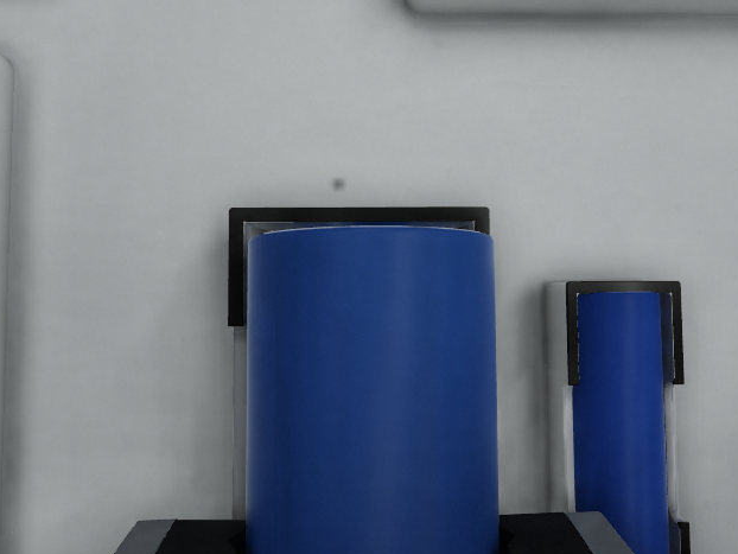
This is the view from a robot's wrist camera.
Range to the spot at pixel (277,29)? -> Roughly 113mm from the viewpoint.
Tell me how far it is between the thick blue cylinder at (376,326) and the spot at pixel (137,158). -> About 67mm.
What depth does the camera see the thick blue cylinder at (376,326) at? -> Somewhere near 69mm.
